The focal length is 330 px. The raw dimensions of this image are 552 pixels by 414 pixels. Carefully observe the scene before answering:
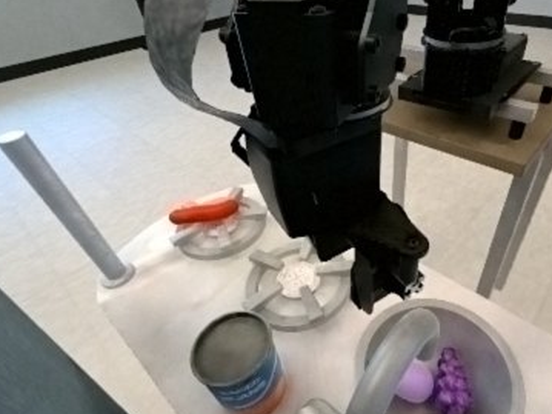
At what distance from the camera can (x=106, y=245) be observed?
466 mm

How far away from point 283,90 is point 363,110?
3.0 cm

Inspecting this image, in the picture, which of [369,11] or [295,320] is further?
[295,320]

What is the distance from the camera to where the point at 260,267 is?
0.441 metres

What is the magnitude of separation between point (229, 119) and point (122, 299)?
1.383ft

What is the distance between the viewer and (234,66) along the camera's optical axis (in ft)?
0.351

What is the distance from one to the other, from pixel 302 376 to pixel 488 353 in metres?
0.198

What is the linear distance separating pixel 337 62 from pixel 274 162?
0.125ft

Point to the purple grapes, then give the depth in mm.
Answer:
[458,400], 288 mm

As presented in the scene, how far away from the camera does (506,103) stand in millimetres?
374

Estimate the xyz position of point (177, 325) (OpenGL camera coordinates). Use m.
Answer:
(-0.104, -0.136, -0.416)

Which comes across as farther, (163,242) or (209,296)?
(163,242)

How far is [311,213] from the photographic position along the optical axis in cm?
13.1

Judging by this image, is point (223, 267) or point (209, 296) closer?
point (209, 296)

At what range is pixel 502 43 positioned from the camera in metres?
0.347

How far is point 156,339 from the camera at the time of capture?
0.409 metres

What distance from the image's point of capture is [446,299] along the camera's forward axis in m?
0.353

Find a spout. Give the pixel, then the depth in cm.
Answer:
(377,377), 16.3 cm

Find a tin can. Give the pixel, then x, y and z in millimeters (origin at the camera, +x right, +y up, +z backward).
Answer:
(246, 383), at (-18, -133, -261)

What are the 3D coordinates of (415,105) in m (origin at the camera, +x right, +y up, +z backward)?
(0.233, 0.168, -0.513)
